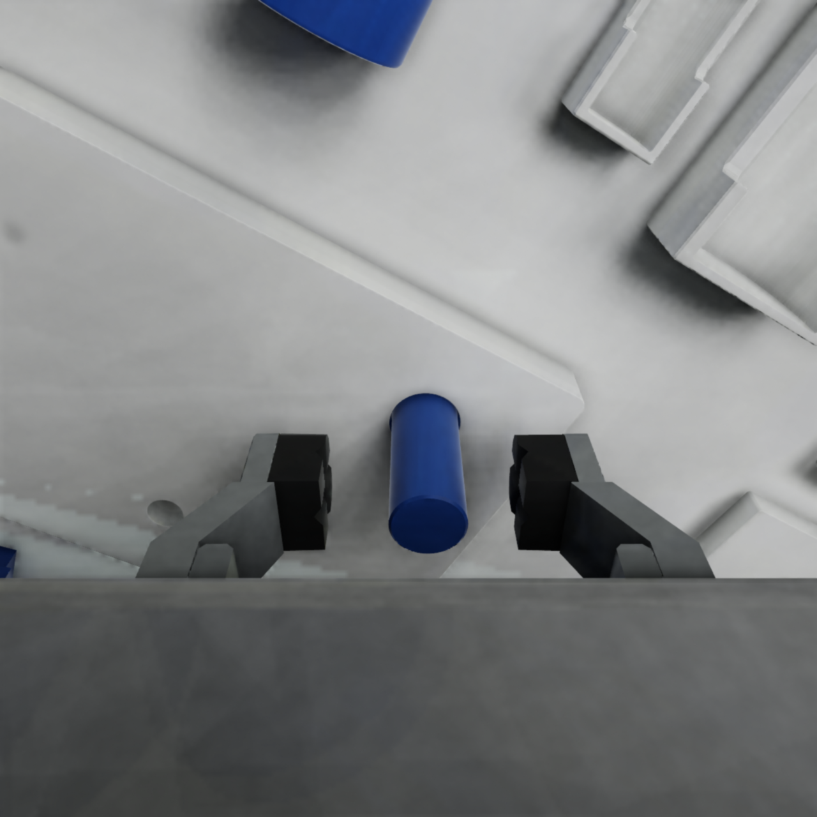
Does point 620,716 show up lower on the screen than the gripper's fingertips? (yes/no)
Yes.
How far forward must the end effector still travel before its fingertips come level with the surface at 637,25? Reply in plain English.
The along-axis distance from the fingertips to the surface at 637,25 works out to 0.030 m.
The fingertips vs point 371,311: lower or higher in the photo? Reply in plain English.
In the photo, the fingertips appear lower than point 371,311.
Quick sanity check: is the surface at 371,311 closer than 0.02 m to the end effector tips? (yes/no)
No.
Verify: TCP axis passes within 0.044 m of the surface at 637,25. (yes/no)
No.
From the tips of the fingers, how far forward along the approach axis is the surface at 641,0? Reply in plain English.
Projected onto the approach axis, the distance from the fingertips to the surface at 641,0 comes to 0.027 m.
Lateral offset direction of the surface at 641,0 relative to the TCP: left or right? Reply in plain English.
To grasp the surface at 641,0, the jaws have to slide right.
